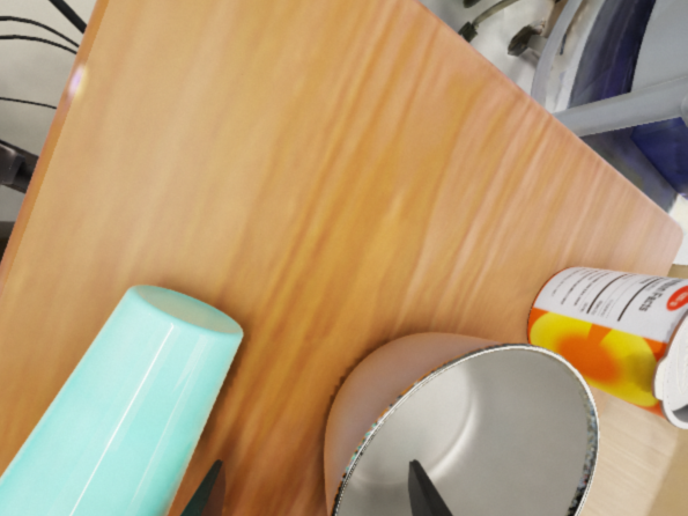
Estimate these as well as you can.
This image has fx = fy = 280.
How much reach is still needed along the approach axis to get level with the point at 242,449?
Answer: 2.7 centimetres
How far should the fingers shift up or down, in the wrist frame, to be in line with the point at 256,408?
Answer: Up: 0.4 centimetres
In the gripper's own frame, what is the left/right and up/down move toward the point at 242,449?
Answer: Left: 3.4 centimetres, down: 1.5 centimetres
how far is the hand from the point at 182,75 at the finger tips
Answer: 14.8 centimetres
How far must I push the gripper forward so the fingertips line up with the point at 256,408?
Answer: 2.9 centimetres
